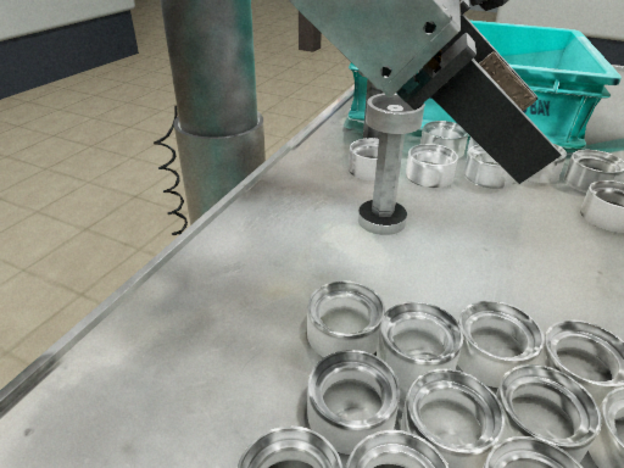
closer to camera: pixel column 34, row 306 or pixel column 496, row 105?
pixel column 496, row 105
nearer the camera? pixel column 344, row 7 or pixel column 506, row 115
pixel column 344, row 7
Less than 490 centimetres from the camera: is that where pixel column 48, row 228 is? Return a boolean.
true
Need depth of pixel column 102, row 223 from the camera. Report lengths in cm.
about 208 centimetres
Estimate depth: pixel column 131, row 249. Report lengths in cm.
about 194 centimetres
